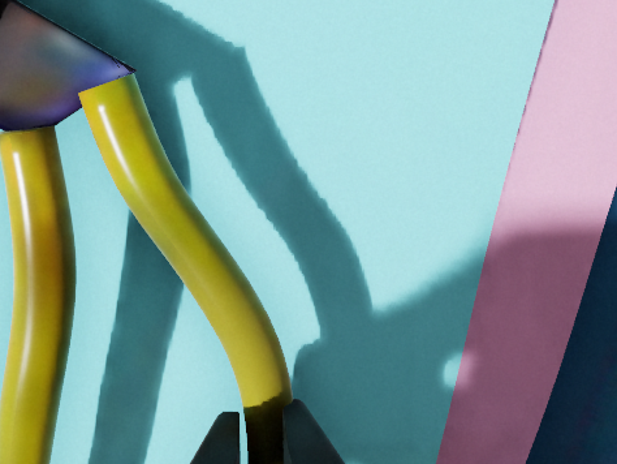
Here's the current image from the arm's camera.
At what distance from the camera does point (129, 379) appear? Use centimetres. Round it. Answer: approximately 13 centimetres
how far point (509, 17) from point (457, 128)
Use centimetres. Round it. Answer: approximately 2 centimetres
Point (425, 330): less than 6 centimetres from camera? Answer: nope
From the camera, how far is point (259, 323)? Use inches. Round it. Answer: approximately 4 inches
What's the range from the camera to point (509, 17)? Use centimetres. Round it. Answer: approximately 11 centimetres
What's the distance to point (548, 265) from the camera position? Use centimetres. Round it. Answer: approximately 13 centimetres
